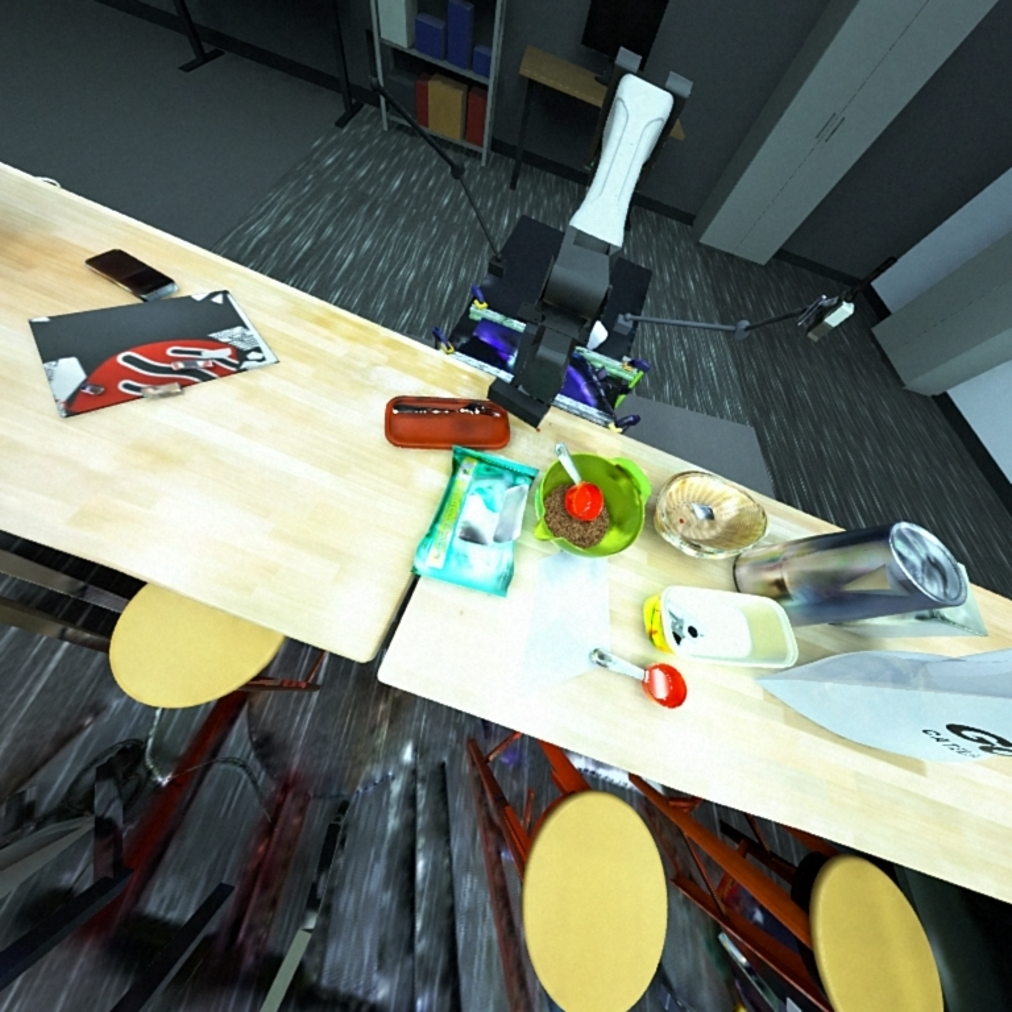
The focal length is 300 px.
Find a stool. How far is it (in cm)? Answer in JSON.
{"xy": [847, 955], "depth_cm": 64.3}
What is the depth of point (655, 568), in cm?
56.1
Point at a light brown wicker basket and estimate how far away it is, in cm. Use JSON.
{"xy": [718, 536], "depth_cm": 56.9}
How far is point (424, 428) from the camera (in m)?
0.572
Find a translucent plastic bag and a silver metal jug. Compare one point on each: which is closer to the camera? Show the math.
Translucent plastic bag: at (970, 687), depth ~ 35.4 cm
Silver metal jug: at (884, 571), depth ~ 39.7 cm
Depths: 35.4 < 39.7
Closer: translucent plastic bag
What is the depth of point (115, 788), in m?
0.862
